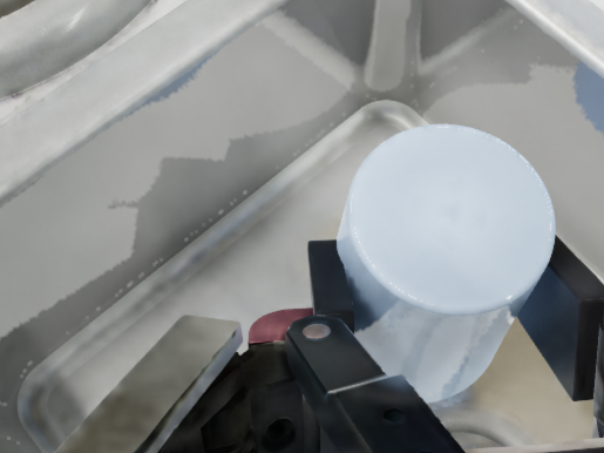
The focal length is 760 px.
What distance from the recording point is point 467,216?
0.137 metres

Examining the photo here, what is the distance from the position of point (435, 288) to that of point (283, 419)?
0.034 meters

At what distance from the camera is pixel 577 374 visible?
13.7 cm

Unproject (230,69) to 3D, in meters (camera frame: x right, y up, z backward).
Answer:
(-0.017, 0.038, -0.183)

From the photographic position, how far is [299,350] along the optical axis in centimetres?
11.6

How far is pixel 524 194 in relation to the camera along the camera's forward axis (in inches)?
5.43

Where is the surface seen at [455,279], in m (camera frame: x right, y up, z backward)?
(0.027, -0.009, -0.132)

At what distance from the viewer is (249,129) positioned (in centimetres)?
20.5

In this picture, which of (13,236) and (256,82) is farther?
(256,82)

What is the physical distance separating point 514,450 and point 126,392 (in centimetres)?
5.1

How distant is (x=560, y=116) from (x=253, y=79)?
0.256 feet

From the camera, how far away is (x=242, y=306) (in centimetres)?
22.2

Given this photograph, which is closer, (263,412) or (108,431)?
(108,431)

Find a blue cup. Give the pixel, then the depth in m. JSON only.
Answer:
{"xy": [442, 274], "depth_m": 0.133}

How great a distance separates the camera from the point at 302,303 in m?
0.221

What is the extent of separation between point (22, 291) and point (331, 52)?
0.101 meters

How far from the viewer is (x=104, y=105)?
0.549ft

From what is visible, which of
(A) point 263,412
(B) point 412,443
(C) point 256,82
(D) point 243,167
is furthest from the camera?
(D) point 243,167
